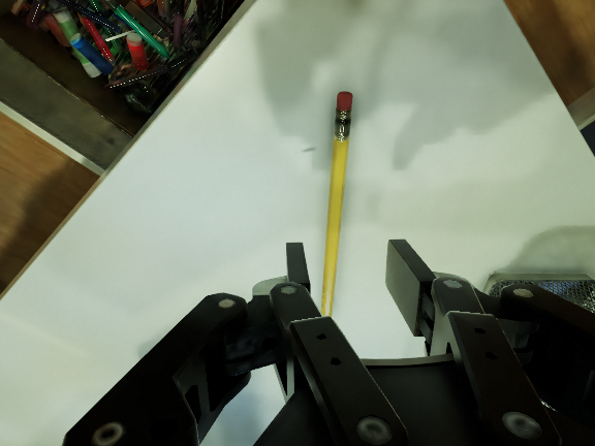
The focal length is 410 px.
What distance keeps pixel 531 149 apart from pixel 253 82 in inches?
5.83

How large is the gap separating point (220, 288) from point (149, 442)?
199mm

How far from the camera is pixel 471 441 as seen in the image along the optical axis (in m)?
0.074

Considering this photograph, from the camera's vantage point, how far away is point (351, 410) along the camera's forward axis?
0.240ft

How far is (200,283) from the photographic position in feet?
0.870

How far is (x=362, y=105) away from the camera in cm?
19.7

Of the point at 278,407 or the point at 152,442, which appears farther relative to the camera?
the point at 278,407

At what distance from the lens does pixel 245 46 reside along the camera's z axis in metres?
0.178

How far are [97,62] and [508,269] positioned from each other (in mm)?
481

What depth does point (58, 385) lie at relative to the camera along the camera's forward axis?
1.083 feet

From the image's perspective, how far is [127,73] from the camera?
0.515 metres

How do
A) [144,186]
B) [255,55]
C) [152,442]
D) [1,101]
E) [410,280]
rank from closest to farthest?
[152,442] → [410,280] → [255,55] → [144,186] → [1,101]

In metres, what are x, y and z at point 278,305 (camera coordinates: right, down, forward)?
(-0.005, 0.023, 0.114)

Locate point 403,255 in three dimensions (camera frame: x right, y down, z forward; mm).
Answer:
(39, 12, 150)

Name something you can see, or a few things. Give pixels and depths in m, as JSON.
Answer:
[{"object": "green glue stick", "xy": [65, 20], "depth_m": 0.448}, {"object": "yellow pencil", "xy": [338, 177], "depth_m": 0.211}, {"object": "blue glue stick", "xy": [99, 61], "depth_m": 0.475}, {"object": "green pen", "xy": [162, 51], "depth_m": 0.470}, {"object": "red glue stick", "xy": [136, 57], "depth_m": 0.478}]

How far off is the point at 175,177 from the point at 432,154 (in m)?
0.137

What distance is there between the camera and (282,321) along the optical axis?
0.352 ft

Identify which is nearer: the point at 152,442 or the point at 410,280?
the point at 152,442
